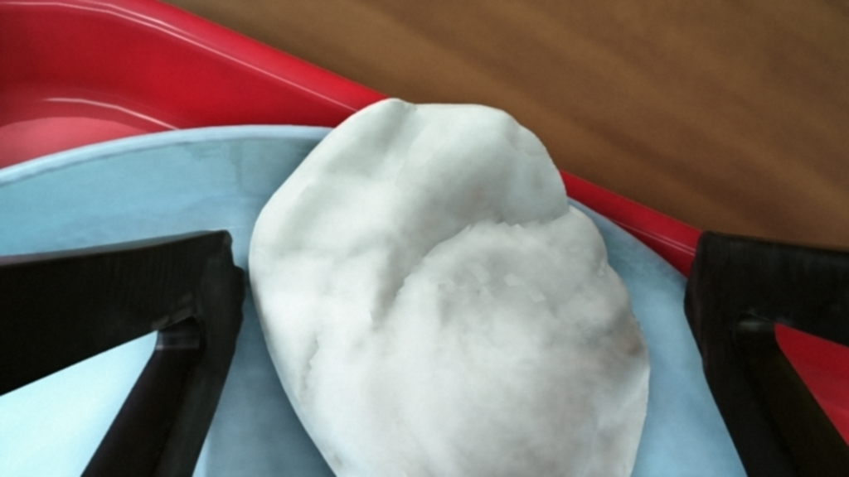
What is the remaining forward travel for the fingers to reach pixel column 274, row 94? 0.8 inches
What is the remaining forward travel for the fingers to reach pixel column 139, row 9? 0.8 inches
What is the remaining forward travel for the fingers to reach pixel column 637, row 139? 2.0 inches
How should I move, left or right, to get my gripper in line with pixel column 637, row 139? right
Shift the hand to face pixel column 139, row 9: how much over and up or down? 2.0 inches left, 1.5 inches up
alignment move for pixel column 274, row 94? 1.2 inches left, 0.9 inches up
Robot, how far up or down in your own frame do you need to shift to line up with pixel column 637, row 139? 0.3 inches up
